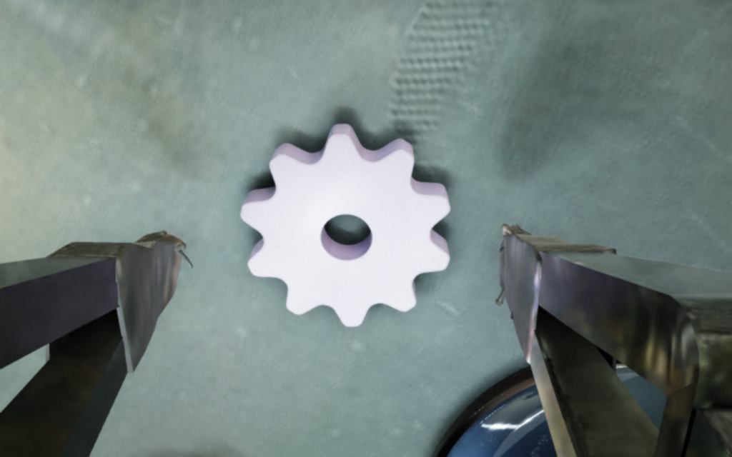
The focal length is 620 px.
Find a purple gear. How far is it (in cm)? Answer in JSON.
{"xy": [304, 249], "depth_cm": 15.9}
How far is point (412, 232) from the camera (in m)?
0.156
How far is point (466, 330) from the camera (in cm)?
18.0
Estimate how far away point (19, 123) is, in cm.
15.5
